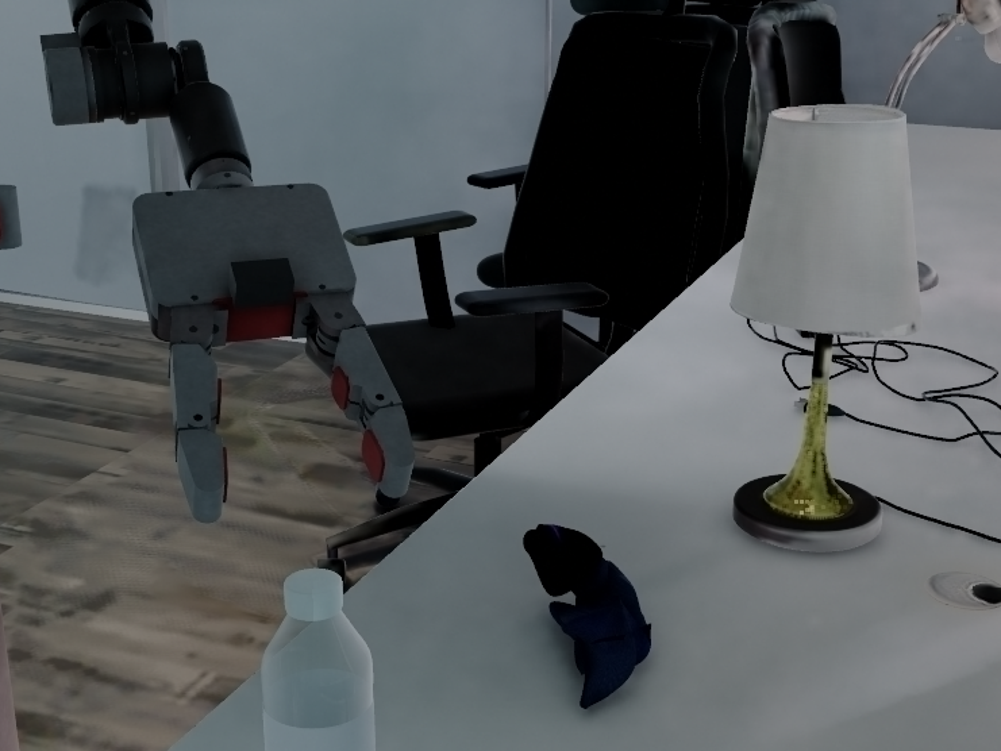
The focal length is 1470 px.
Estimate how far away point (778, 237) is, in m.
1.227
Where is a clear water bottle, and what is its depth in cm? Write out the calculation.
Location: (334, 742)
Edges: (262, 697), (374, 693)
Apparent span = √((374 - 262)² + (697 - 693)²) = 112 px
Physical span ≈ 6.0 cm
Distance = focal length · physical span / apparent span = 1470 · 6.0 / 112 = 78.8 cm
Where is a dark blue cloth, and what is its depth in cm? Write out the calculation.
Location: (574, 567)
Edges: (554, 619), (634, 591)
Apparent span = √((634 - 554)² + (619 - 591)²) = 85 px
Physical span ≈ 6.7 cm
Distance = focal length · physical span / apparent span = 1470 · 6.7 / 85 = 115.9 cm
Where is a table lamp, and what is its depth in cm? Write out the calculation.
Location: (809, 234)
Edges: (823, 105), (829, 551)
Apparent span = √((829 - 823)² + (551 - 105)²) = 446 px
Physical span ≈ 39.3 cm
Distance = focal length · physical span / apparent span = 1470 · 39.3 / 446 = 129.5 cm
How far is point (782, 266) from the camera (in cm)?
122.7
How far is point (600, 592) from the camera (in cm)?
117.4
